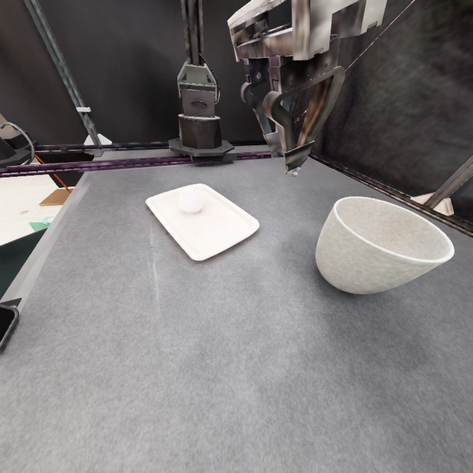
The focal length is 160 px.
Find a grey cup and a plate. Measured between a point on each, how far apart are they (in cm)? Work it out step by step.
Grey cup: pixel (361, 247), depth ≈ 14.8 cm
Plate: pixel (226, 230), depth ≈ 28.4 cm
Gap across the image ≈ 13.7 cm
Depth gap = 28.4 − 14.8 = 13.6 cm
Total distance = √(gap across the image² + depth gap²) = √(13.7² + 13.6²) = 19.3 cm
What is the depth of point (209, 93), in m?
0.43
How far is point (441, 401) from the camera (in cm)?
14.1
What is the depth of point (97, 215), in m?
0.29
